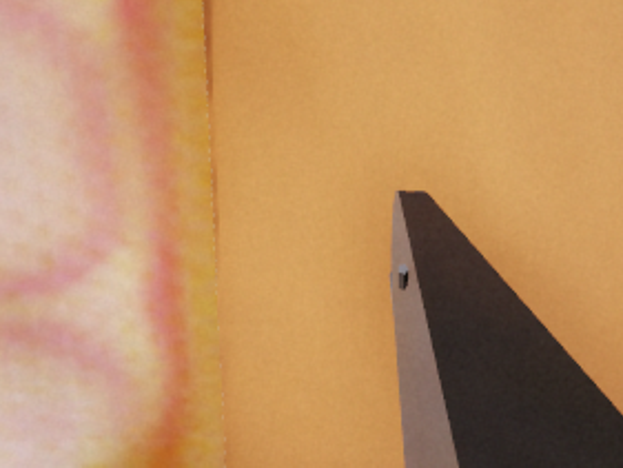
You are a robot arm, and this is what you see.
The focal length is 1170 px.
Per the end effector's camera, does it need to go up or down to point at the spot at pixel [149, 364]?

Down

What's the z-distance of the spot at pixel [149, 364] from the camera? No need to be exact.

0.09 m

